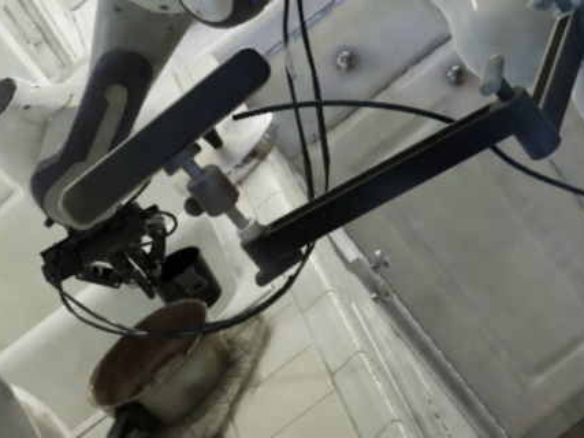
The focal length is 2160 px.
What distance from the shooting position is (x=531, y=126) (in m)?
1.435

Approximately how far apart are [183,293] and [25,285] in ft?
1.985

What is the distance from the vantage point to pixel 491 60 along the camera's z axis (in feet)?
4.716

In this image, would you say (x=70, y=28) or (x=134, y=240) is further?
(x=70, y=28)

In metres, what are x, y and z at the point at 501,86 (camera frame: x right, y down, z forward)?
(0.138, -0.087, 1.429)

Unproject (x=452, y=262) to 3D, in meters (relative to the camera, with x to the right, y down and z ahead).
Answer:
(0.243, 0.066, 3.293)

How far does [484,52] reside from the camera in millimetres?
1881

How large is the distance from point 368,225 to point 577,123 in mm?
350

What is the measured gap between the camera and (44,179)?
233.5cm

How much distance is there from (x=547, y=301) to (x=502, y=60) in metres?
1.941

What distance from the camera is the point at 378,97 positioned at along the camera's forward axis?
125.35 inches

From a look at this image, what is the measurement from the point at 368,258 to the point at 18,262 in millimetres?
534

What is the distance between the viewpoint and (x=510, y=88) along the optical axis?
1434 mm

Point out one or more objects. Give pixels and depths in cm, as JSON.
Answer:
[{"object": "pot", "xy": [183, 390], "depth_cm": 221.1}]

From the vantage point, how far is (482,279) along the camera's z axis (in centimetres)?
331.3

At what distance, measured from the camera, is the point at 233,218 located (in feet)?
4.962

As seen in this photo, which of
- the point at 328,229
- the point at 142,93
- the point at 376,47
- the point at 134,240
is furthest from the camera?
the point at 376,47

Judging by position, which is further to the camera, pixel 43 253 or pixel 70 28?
pixel 70 28
